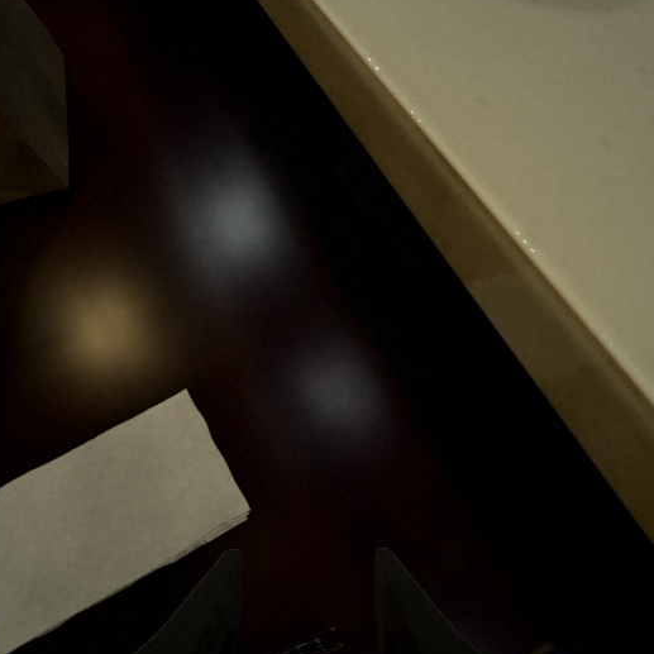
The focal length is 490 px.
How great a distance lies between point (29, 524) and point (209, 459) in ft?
0.356

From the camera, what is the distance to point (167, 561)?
28.6 centimetres

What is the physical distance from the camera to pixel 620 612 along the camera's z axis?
0.951 ft

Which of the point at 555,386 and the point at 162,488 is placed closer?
the point at 555,386

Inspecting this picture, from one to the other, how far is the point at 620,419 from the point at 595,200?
0.187 feet

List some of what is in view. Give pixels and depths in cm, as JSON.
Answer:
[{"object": "white napkin", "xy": [141, 516], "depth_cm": 29.5}]

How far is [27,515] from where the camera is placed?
29.1 cm

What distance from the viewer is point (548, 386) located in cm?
13.4

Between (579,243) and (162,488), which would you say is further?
(162,488)

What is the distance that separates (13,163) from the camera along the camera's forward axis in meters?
0.374

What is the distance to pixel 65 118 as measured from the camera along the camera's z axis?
1.488ft

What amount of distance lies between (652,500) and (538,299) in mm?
51

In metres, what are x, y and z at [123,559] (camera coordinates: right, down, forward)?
(-0.117, 0.133, 0.284)

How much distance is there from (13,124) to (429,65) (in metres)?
0.342

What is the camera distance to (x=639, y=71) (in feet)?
0.526

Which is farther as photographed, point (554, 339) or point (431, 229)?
point (431, 229)

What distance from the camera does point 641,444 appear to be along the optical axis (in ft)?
0.365

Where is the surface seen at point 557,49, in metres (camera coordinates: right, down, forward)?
(0.079, -0.095, 0.164)
